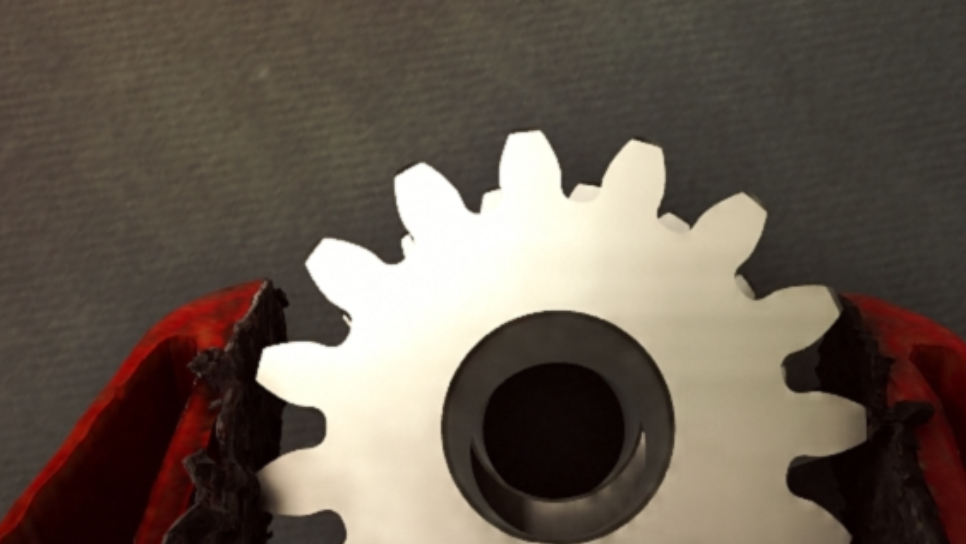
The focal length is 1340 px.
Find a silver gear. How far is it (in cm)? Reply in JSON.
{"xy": [664, 325], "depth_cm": 9.2}
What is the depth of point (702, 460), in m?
0.090
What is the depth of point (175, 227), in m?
0.147
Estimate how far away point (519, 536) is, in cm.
8.9
